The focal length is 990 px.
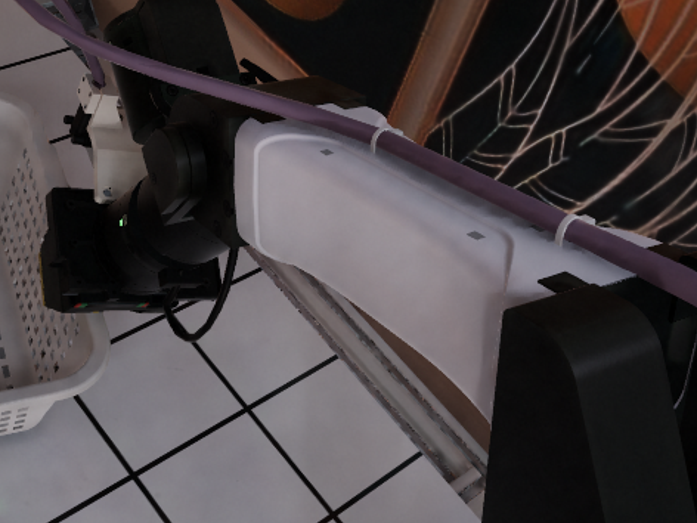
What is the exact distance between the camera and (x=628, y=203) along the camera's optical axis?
2.100 feet

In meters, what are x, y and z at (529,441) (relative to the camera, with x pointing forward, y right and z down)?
(0.250, 0.045, 0.045)

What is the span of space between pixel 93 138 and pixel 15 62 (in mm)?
373

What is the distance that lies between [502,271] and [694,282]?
0.050 metres

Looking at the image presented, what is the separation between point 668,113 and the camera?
59.5 centimetres

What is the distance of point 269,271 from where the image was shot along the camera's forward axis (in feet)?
2.925

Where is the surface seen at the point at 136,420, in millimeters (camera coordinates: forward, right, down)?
(696, -150, 113)

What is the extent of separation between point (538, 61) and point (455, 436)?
33.4 cm

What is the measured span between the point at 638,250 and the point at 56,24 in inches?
9.60

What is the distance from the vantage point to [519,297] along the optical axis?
26.7cm

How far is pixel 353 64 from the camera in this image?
0.778 meters

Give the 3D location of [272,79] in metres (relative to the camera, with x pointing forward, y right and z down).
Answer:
(0.472, -0.036, -0.087)

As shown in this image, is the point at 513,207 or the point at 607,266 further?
the point at 513,207

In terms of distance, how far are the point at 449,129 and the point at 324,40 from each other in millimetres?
138

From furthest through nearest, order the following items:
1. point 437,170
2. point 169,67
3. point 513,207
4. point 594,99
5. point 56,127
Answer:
1. point 56,127
2. point 594,99
3. point 169,67
4. point 437,170
5. point 513,207

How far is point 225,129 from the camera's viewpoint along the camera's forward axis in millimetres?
393

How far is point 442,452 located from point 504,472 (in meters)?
0.560

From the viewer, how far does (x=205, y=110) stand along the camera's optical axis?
40.5 cm

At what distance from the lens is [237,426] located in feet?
2.347

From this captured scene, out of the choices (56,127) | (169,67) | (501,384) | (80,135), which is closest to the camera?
(501,384)

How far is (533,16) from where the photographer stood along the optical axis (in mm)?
638

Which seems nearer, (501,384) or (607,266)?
(501,384)

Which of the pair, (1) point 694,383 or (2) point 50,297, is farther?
(2) point 50,297
